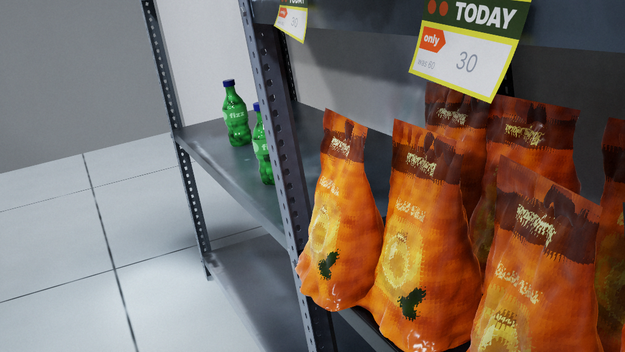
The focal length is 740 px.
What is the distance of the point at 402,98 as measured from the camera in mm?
1576

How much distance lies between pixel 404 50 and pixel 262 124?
1.096 ft

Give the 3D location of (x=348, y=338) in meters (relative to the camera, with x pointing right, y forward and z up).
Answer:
(0.079, 1.632, -0.358)

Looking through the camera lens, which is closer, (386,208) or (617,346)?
(617,346)

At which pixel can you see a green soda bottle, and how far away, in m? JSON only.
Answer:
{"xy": [237, 137], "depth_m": 1.805}

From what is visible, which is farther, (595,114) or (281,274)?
(281,274)

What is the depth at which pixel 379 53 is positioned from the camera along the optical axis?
1623 mm

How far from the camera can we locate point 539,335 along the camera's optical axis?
56.0cm

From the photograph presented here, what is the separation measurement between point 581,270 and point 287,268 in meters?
1.565

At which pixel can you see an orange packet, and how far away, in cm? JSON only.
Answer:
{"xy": [528, 205], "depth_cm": 61.2}

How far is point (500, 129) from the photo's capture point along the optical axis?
898 mm

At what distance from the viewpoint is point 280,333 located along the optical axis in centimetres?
170.8

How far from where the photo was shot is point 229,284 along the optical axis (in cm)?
202.8

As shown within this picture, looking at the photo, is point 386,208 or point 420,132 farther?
point 386,208

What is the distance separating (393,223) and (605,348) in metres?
0.259

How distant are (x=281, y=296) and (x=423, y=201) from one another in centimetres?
115.5

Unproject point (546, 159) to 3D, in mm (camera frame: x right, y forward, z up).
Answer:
(256, 810, 18)

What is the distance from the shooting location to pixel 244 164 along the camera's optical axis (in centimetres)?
165.0

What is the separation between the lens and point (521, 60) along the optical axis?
114.0cm
